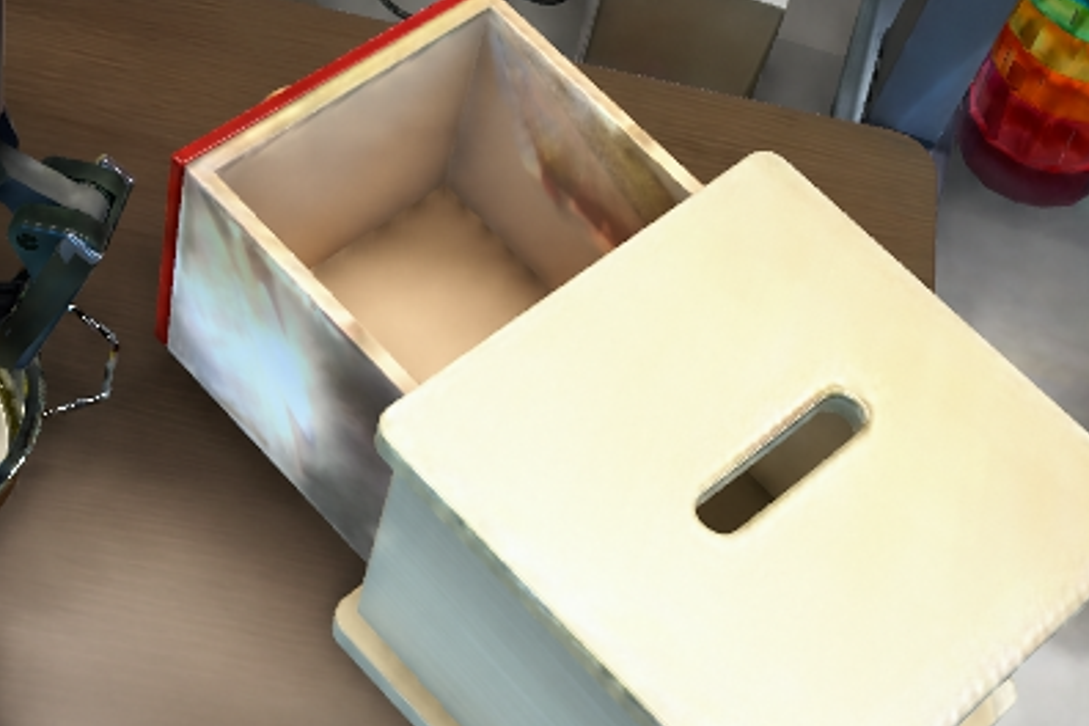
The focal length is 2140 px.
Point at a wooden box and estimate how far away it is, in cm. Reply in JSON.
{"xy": [798, 617], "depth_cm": 51.2}
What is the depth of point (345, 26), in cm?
72.9
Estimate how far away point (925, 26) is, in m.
1.510
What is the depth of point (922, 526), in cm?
53.2
